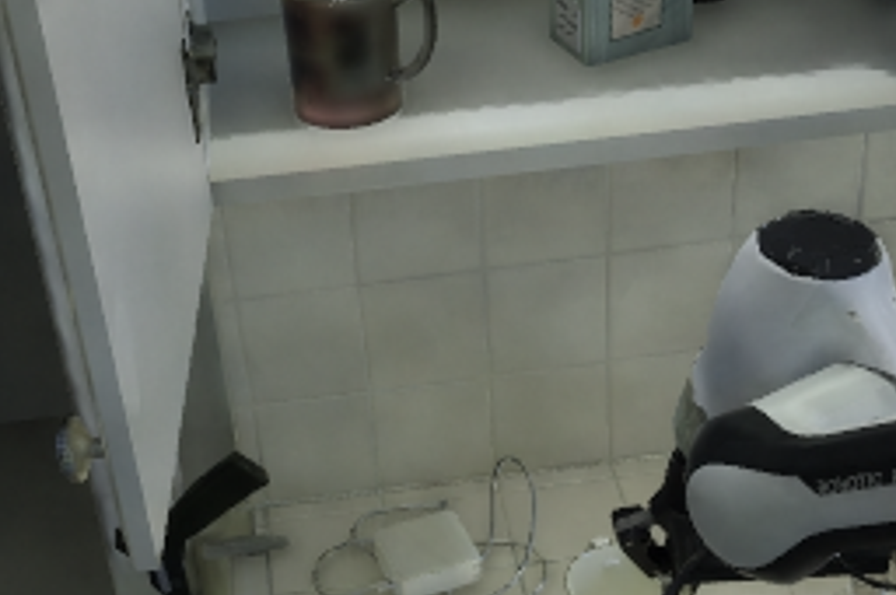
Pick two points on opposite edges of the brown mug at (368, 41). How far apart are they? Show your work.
Actual size ≈ 9.9 cm
Opposite edges: (287, 52), (436, 33)
Size in pixels = √((436 - 287)² + (52 - 33)²) = 150 px
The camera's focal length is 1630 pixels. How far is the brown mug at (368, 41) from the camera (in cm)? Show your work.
Depth = focal length × actual size / size in pixels = 1630 × 9.9 / 150 = 107.6 cm
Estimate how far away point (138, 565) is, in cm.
75.0
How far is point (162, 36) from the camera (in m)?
0.91
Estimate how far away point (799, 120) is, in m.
1.06
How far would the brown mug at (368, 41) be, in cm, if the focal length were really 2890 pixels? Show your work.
Depth = focal length × actual size / size in pixels = 2890 × 9.9 / 150 = 190.7 cm
